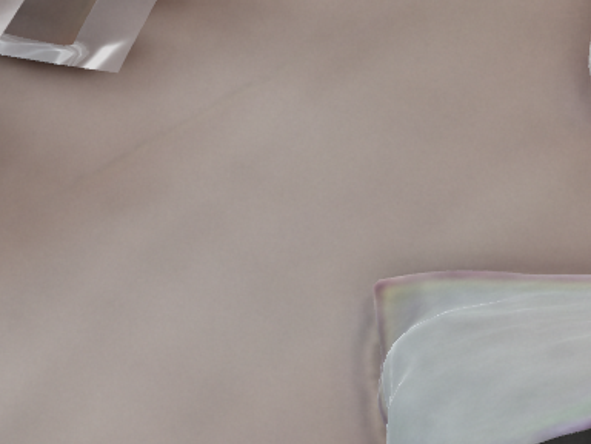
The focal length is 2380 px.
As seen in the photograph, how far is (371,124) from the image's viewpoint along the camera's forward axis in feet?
2.004

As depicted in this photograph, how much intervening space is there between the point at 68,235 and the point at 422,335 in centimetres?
12.0

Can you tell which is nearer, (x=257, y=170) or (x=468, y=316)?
(x=468, y=316)

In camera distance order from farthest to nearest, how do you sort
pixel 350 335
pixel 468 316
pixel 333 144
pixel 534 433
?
pixel 333 144 > pixel 350 335 > pixel 468 316 > pixel 534 433

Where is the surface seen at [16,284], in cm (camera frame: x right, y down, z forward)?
(-7.1, 1.6, 60.7)

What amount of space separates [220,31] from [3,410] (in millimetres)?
126

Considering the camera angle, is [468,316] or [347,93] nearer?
[468,316]

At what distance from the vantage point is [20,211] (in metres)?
0.622

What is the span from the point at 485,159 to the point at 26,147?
126mm

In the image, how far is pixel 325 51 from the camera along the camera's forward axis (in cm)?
63.0

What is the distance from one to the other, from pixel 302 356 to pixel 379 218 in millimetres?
43

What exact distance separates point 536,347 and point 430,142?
0.333ft

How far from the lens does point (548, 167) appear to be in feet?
1.930

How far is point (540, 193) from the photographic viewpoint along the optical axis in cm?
58.4

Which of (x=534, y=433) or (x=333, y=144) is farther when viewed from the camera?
(x=333, y=144)

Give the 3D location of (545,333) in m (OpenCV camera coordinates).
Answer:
(0.054, 0.024, 0.520)

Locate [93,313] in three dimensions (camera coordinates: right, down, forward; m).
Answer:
(-0.051, 0.023, 0.595)

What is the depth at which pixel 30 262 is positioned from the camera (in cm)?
61.1

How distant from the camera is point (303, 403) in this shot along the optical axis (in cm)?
56.3

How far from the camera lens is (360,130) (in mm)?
610

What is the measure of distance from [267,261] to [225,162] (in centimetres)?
3.6

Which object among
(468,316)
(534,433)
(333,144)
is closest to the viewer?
(534,433)

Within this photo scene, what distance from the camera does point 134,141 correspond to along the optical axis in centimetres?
62.7
